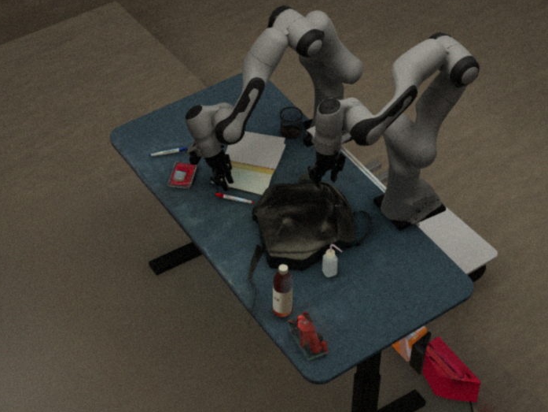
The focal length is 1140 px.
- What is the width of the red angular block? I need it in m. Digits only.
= 0.17
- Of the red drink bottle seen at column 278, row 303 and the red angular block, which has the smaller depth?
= red drink bottle
